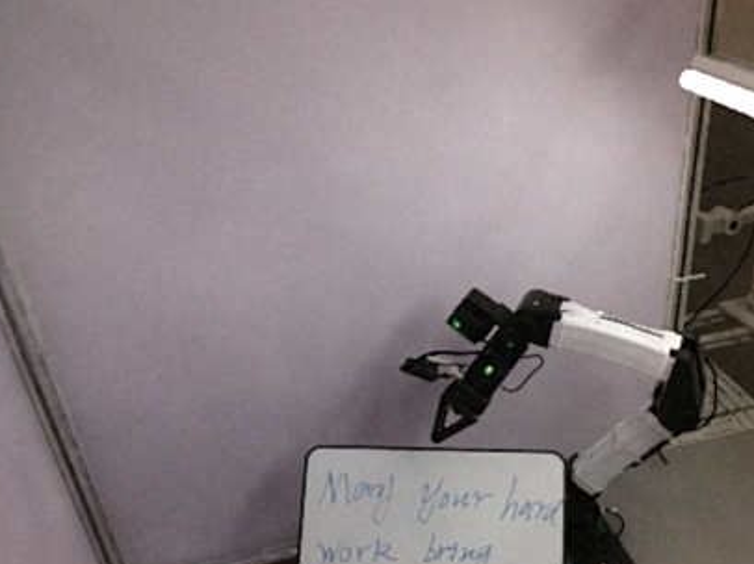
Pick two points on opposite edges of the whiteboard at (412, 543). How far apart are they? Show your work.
True span ≈ 41.8 cm
Edges: (299, 539), (566, 550)
Span in pixels = √((566 - 299)² + (550 - 539)²) = 267 px
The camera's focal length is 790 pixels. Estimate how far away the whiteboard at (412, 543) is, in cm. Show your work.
Distance from the camera = focal length × true span / span in pixels = 790 × 41.8 / 267 = 123.7 cm
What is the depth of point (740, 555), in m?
1.359
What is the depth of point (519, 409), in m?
1.474
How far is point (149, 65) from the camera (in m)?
0.997
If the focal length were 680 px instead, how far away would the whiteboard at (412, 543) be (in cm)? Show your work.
Distance from the camera = focal length × true span / span in pixels = 680 × 41.8 / 267 = 106.5 cm
